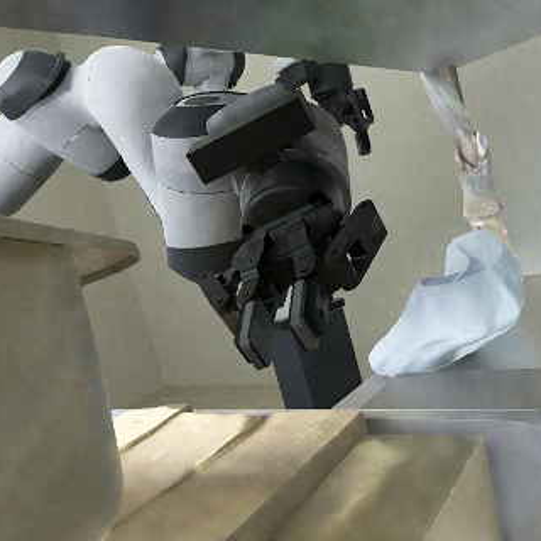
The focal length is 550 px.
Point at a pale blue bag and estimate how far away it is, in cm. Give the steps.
Location: (475, 310)
Endpoints: (414, 287), (485, 343)
Size in pixels = sqrt((485 - 414)^2 + (343 - 287)^2) = 90 px
True size ≈ 11.2 cm
Distance from the camera = focal length * true size / size in pixels = 550 * 11.2 / 90 = 68.4 cm
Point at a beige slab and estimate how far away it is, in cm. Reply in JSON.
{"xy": [178, 445], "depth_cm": 34.3}
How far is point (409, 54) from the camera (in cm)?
83.1
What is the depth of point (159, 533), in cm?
24.6
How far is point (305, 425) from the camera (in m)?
0.328
